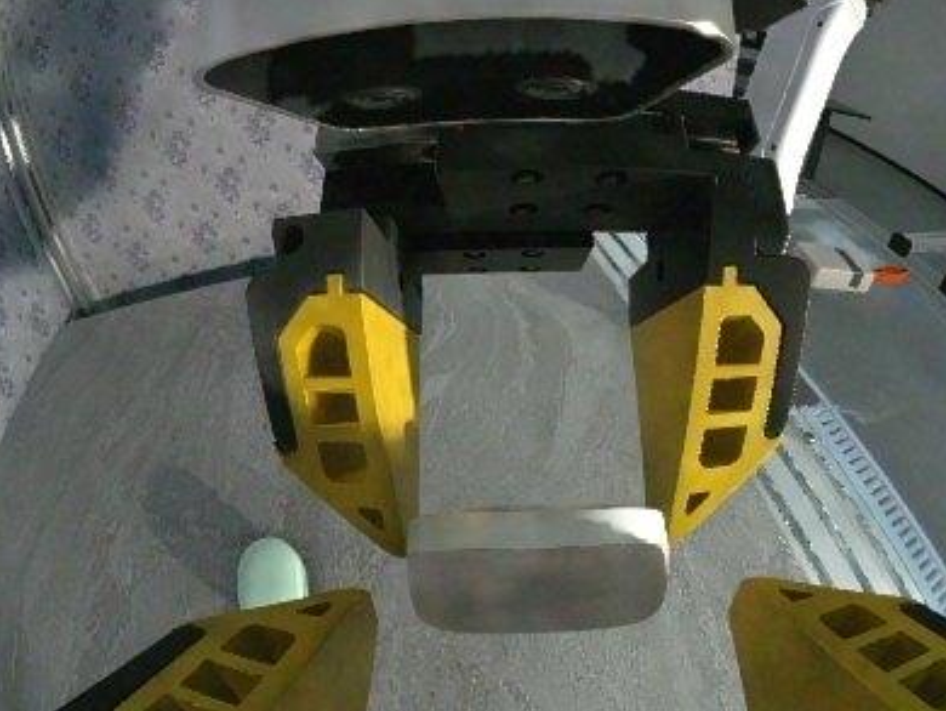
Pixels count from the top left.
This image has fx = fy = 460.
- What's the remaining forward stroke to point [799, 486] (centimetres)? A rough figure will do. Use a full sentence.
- The remaining forward travel before the fingers are even with point [799, 486] is 18 cm.
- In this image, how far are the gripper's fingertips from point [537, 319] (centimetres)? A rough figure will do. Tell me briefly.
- Straight-line range from the fingertips to point [537, 319]: 36 cm.
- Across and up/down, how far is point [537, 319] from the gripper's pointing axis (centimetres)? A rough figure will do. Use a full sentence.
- In gripper coordinates, pointing the fingers straight at point [537, 319] calls for a shift of 1 cm right and 4 cm down.
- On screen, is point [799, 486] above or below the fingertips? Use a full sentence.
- In the shot, point [799, 486] is above the fingertips.
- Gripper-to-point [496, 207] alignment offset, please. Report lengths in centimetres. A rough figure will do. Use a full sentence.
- Along its own axes, the gripper should go toward point [496, 207] by 1 cm left and 8 cm up.
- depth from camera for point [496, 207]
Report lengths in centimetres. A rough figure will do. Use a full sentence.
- Point [496, 207] lies at roughly 10 cm from the camera.
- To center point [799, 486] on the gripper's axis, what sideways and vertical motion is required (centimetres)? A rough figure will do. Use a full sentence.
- To line the gripper up with point [799, 486] in its own frame, it should move 20 cm right and 12 cm down.
